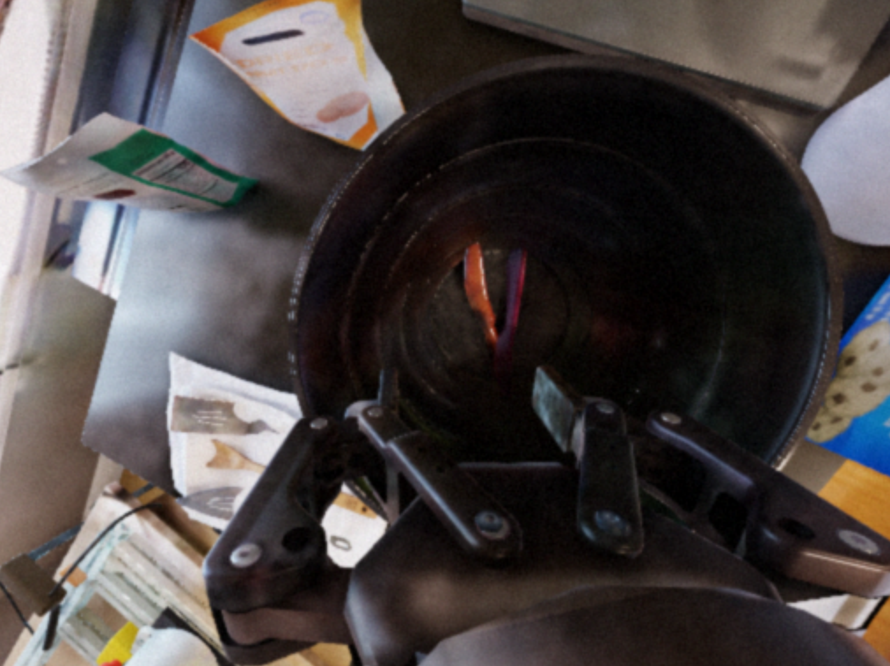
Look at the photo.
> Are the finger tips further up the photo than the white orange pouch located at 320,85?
No
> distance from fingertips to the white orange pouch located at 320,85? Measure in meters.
About 0.356 meters
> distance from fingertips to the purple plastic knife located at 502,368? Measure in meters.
About 0.262 meters
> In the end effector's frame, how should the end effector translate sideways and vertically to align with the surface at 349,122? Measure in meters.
Left: 0.086 meters, up: 0.171 meters
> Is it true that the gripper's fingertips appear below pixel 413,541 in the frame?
No
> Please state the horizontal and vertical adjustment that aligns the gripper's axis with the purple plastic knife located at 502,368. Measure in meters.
Right: 0.091 meters, down: 0.097 meters
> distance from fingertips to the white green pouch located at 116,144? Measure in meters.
About 0.375 meters
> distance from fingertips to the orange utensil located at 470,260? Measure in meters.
About 0.269 meters
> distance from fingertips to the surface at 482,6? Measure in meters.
About 0.438 meters
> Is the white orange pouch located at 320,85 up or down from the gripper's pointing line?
Up
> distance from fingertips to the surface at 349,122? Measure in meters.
About 0.380 meters
